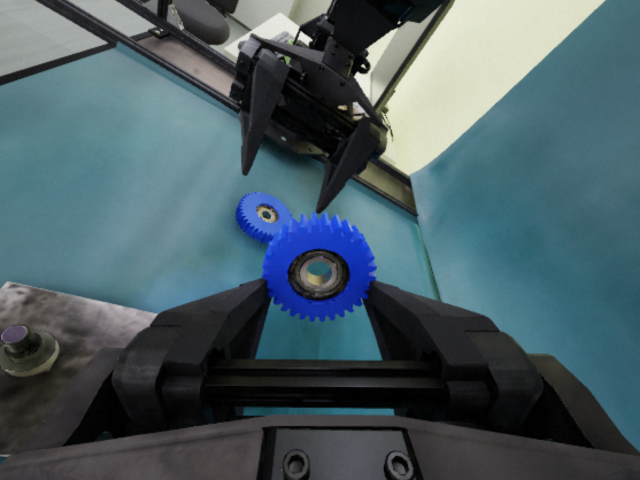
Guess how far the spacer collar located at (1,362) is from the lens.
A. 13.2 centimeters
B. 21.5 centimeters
A.
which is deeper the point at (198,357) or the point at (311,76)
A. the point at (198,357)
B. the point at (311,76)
B.
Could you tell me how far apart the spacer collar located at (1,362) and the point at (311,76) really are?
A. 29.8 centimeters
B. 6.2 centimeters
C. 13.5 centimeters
A.
